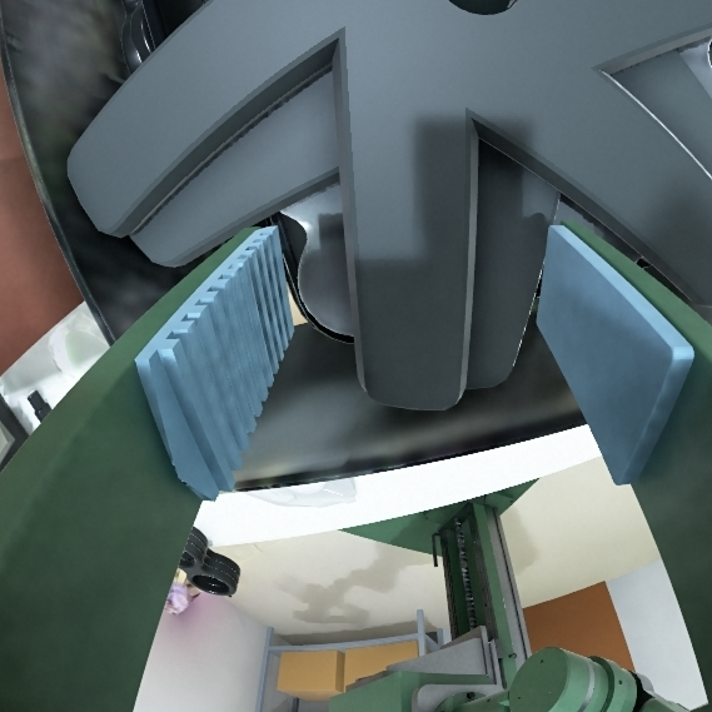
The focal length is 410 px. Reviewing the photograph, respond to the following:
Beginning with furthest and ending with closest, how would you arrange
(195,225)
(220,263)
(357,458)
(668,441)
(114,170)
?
1. (357,458)
2. (195,225)
3. (114,170)
4. (220,263)
5. (668,441)

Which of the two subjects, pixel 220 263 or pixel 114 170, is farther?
pixel 114 170

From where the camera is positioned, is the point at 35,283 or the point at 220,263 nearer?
the point at 220,263

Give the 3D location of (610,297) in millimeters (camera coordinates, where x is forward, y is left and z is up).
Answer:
(48, -35, 8)

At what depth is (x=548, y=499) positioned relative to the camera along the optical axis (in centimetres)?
136.7

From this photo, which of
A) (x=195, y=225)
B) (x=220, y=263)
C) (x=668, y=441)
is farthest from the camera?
(x=195, y=225)

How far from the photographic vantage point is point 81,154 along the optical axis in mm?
92

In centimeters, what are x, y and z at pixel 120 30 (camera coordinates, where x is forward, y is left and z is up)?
(11.7, 10.6, 13.8)

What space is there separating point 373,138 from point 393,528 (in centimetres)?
112.1

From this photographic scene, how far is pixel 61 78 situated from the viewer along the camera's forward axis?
9.0 centimetres

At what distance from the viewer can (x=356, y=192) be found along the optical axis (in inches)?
3.74

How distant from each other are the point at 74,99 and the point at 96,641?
152 mm

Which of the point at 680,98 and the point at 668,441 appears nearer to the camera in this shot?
the point at 668,441

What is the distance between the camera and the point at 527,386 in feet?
0.461

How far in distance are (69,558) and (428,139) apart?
0.099 m

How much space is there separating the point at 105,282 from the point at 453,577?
969 mm

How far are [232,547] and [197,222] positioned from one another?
182.1cm

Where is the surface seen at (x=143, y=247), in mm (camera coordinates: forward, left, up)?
(120, 71, 35)

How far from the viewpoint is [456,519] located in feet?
3.094

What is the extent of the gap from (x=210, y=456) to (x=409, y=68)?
8.8 cm

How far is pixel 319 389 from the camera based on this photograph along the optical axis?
18.0 centimetres

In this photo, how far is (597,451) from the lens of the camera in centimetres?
29.4

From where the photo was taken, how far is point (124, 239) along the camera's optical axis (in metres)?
0.124
